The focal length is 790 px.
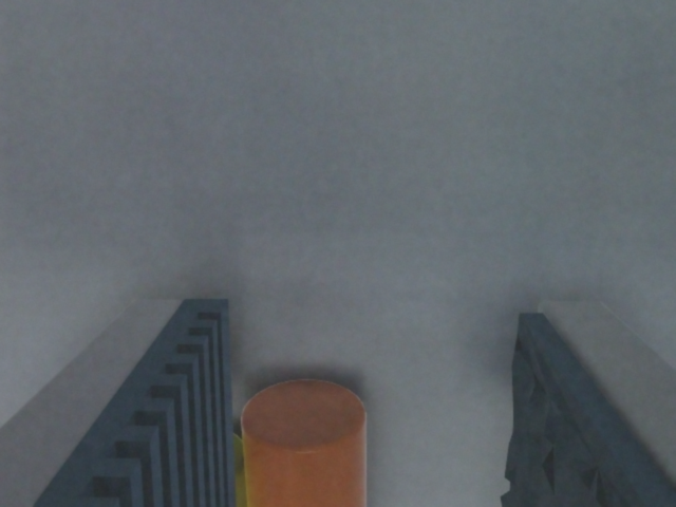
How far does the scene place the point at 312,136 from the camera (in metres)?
0.085

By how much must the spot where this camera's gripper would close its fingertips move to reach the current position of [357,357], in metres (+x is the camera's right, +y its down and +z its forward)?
(0.000, -0.003, 0.021)

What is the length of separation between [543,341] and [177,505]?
31 millimetres

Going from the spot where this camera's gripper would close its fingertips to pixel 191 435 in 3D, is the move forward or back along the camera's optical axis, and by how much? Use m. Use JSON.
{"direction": "back", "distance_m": 0.017}

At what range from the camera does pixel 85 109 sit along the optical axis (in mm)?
85

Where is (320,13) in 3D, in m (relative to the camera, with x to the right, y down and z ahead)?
(-0.002, -0.024, 0.080)

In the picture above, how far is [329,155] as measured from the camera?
8.6 cm

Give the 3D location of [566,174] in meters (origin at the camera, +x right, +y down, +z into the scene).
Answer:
(0.025, -0.009, 0.086)

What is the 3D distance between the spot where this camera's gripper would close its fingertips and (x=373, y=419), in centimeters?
2.5

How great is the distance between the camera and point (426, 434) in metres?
0.100

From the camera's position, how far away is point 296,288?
0.092 m

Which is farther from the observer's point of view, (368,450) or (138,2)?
(368,450)

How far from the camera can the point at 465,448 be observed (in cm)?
10.0

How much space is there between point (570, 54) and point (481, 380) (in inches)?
1.57

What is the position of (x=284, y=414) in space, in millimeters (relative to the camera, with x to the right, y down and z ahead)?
(-6, 18, 90)

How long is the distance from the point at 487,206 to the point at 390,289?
0.015 m

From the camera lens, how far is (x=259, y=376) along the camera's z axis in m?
0.097

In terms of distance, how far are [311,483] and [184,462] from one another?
3.4 cm

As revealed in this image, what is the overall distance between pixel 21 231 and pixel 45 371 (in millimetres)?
18

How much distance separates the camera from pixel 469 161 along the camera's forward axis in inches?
3.38

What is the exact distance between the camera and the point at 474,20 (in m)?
0.080

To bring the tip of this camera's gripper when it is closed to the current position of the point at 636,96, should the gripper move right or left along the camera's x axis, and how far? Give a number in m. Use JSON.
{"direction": "right", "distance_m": 0.029}

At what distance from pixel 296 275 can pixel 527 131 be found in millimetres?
30
